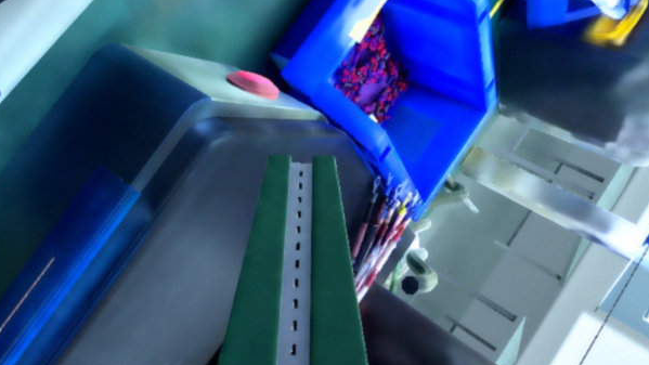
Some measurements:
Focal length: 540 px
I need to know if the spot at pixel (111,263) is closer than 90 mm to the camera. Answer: nope
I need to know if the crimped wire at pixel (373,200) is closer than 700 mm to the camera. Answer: yep
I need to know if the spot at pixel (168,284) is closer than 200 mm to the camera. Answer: nope
